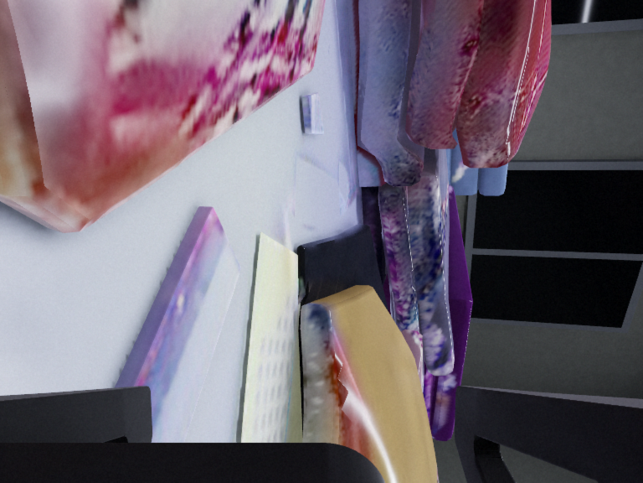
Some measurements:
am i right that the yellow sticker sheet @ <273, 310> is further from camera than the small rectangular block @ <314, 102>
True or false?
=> false
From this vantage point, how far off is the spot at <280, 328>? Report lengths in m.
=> 0.305
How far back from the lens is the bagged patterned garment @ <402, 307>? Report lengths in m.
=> 0.659
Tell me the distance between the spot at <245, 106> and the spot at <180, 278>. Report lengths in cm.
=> 8.3
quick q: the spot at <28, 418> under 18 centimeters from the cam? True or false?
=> true
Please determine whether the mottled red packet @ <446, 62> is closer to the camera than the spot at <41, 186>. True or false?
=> false
